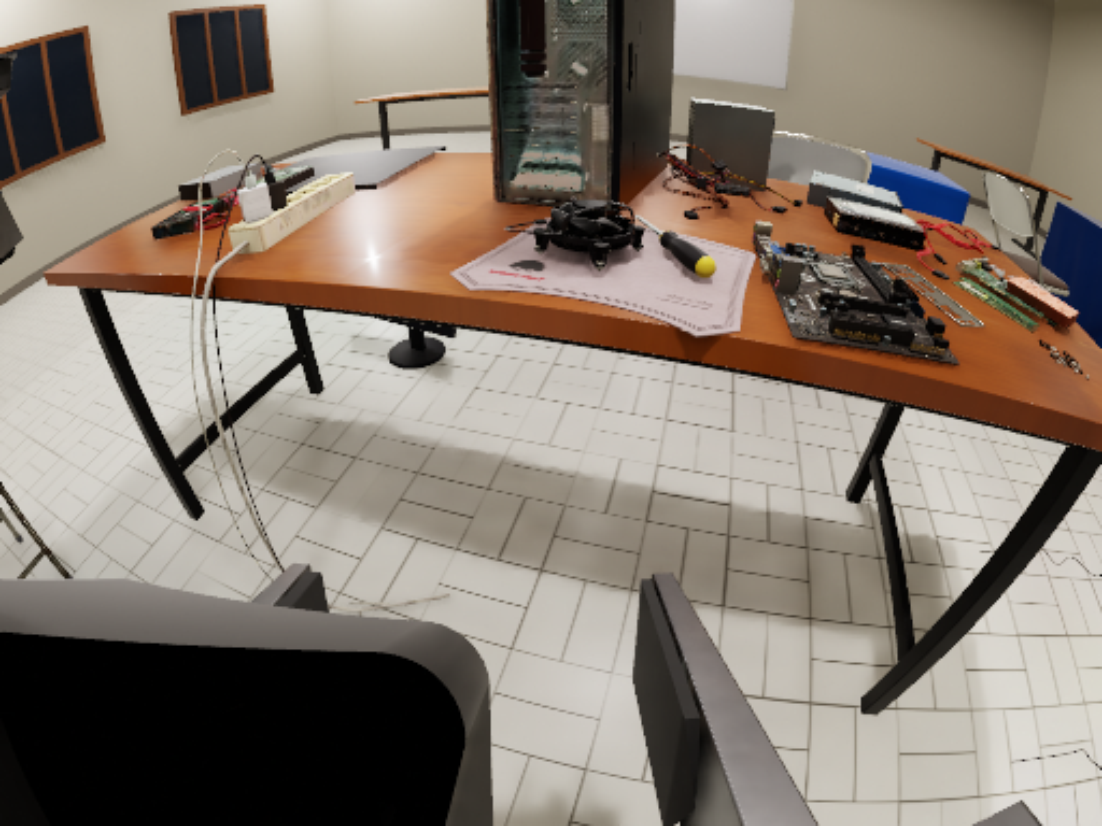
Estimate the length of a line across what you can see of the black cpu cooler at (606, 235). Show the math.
Actual size ≈ 10.0 cm
Edges: (547, 227), (641, 241)
Size in the image = √((641 - 547)² + (241 - 227)²) = 95 px
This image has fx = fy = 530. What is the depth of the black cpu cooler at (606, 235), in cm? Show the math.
Distance = focal length × actual size / size in the image = 530 × 10.0 / 95 = 55.8 cm
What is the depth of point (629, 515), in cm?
124.2
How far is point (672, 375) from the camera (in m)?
1.719
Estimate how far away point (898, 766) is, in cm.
69.0
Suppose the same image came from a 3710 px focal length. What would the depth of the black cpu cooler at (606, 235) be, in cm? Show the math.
Distance = focal length × actual size / size in the image = 3710 × 10.0 / 95 = 390.5 cm
